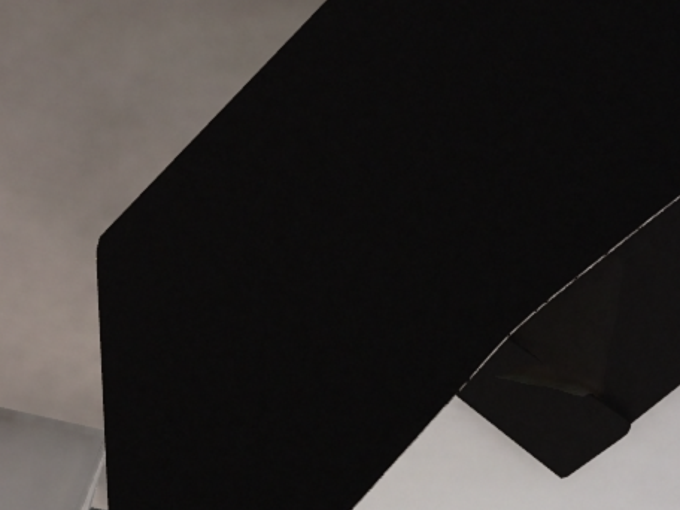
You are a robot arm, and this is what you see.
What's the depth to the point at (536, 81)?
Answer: 4.9in
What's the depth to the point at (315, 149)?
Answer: 6.5in
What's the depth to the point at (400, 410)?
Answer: 4.3in
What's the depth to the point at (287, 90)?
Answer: 7.5in
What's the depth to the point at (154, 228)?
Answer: 8.0in
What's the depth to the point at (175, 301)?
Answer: 6.9in
